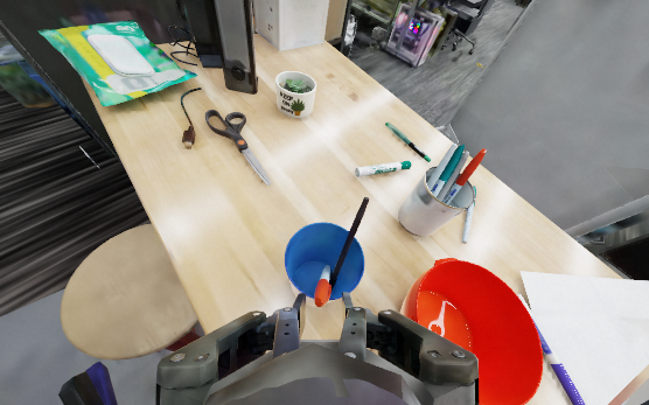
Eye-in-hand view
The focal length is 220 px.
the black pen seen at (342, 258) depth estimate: 24.7 centimetres
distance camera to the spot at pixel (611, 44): 92.2 centimetres
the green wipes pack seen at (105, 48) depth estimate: 44.1 centimetres
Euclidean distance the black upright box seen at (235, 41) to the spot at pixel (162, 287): 56.8 centimetres
